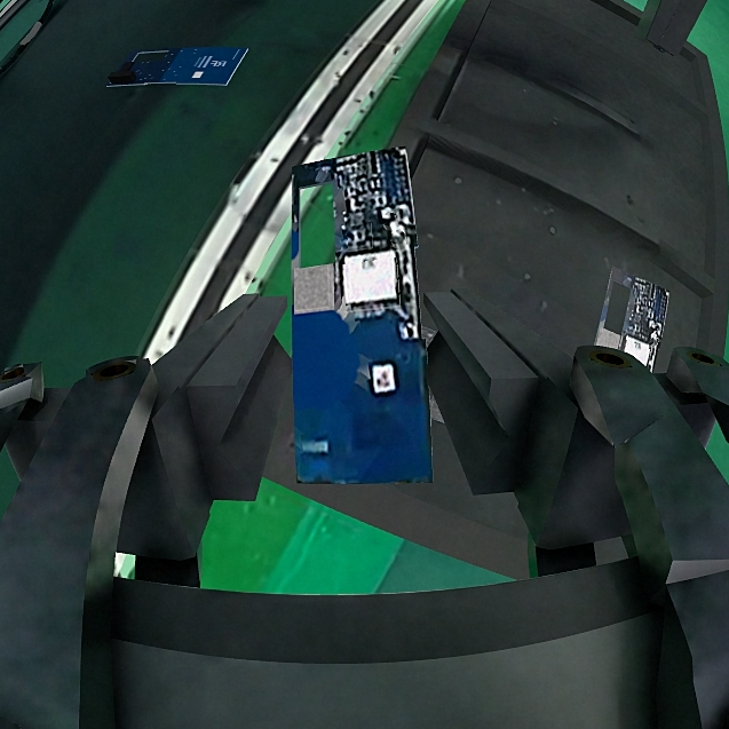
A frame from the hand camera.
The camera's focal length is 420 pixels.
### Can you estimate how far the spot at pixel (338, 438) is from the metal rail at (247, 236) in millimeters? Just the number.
129

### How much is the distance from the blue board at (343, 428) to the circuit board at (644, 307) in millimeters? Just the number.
178

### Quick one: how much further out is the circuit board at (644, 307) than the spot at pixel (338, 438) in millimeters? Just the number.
76

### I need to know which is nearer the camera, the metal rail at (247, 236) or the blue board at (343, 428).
blue board

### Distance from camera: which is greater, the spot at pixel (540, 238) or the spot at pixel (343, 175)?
spot at pixel (540, 238)

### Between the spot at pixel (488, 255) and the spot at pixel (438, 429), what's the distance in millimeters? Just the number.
87

